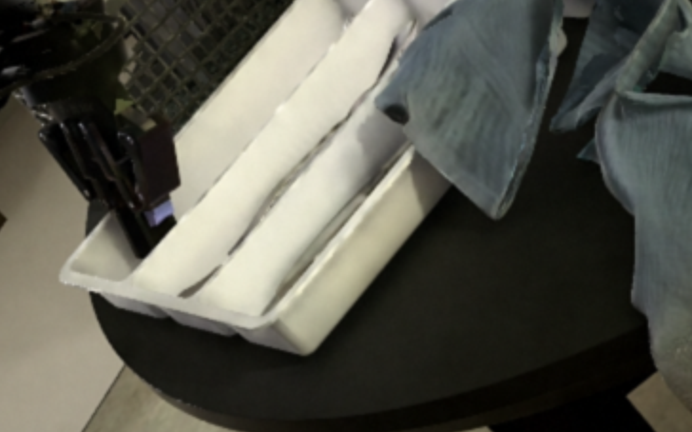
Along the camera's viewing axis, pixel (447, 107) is 1.82 m out.
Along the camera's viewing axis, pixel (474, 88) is 1.81 m out.
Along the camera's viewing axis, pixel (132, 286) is 1.94 m out.
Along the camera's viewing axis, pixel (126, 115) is 1.95 m out.
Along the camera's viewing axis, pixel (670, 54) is 1.71 m out.
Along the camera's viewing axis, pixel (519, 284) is 1.73 m out.
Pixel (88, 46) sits 1.94 m from the camera.
